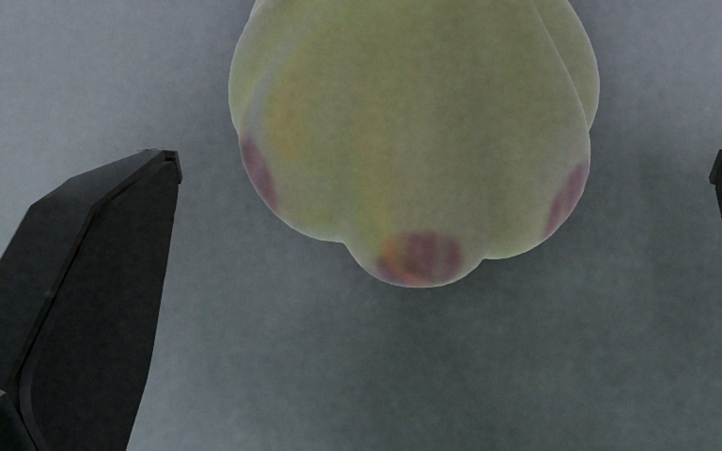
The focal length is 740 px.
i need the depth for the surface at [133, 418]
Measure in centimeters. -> 9.2 cm
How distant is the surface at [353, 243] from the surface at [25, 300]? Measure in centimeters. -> 4.8 cm
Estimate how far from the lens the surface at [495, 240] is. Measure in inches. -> 4.3 in
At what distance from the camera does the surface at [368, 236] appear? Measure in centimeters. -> 10.2 cm
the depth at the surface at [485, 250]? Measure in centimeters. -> 10.8 cm
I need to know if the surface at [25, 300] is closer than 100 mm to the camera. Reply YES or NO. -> YES
